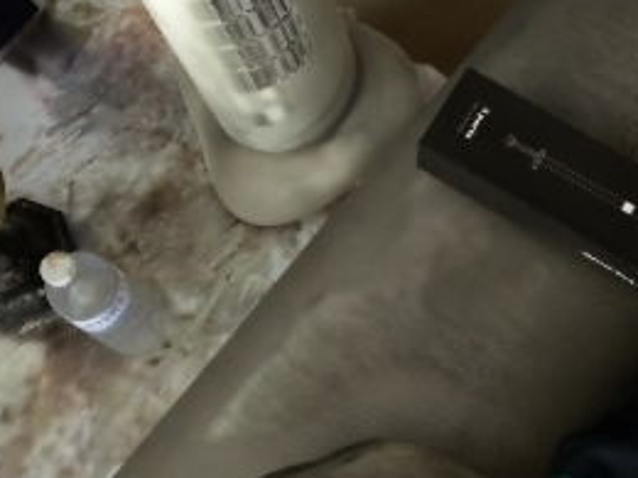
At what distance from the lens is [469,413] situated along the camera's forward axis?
1.066 metres

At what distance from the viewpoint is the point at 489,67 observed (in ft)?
3.804

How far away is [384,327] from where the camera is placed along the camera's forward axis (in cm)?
107.2

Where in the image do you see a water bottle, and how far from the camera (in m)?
(116,314), 1.173 m

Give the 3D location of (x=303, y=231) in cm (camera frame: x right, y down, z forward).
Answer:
(-1.6, -0.9, 128.5)

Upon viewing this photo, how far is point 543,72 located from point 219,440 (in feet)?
1.445

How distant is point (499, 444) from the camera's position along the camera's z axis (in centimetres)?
107.5

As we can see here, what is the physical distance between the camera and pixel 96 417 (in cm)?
127.0

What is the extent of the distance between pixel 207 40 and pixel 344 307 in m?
0.261

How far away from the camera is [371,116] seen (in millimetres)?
1253

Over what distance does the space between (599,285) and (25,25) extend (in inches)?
29.54

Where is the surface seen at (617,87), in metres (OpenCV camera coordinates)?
(0.275, -0.139, 1.107)

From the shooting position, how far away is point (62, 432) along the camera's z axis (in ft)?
4.178

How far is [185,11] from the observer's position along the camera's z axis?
997 mm
